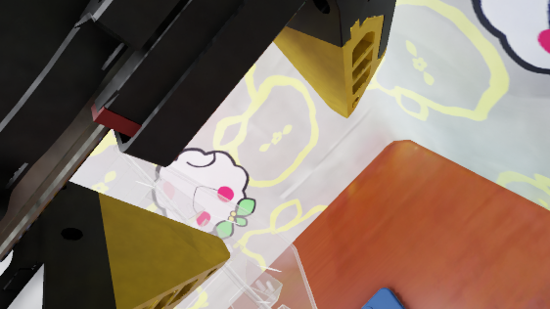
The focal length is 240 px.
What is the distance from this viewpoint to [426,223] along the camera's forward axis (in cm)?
29.0

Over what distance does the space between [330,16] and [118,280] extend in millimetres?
102

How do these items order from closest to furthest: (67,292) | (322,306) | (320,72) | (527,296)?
1. (67,292)
2. (320,72)
3. (527,296)
4. (322,306)

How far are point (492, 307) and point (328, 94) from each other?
261 mm

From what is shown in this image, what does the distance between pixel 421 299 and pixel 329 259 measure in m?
0.15

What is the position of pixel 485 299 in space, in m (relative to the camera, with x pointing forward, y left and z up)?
(0.205, -0.204, -0.139)

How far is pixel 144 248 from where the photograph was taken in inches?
4.12

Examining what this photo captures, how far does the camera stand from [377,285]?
0.972 feet

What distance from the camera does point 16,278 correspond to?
0.256ft

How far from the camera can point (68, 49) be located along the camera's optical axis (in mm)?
42

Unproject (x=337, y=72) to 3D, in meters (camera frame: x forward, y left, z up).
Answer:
(0.084, -0.023, 0.029)

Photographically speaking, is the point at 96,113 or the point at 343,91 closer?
the point at 96,113

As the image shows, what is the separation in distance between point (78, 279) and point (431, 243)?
32.3cm

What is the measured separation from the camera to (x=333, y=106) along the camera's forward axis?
0.12m

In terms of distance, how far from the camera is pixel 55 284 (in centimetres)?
7.6

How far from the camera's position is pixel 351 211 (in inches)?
15.78

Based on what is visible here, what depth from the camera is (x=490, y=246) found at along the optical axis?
22.4 cm

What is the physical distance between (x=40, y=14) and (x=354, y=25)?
0.199 ft

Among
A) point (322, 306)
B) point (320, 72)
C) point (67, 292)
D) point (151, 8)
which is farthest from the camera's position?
point (322, 306)

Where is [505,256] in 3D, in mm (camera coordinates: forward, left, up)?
(210, -231, -101)

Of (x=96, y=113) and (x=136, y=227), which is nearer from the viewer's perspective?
(x=96, y=113)

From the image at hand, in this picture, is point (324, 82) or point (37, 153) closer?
point (37, 153)
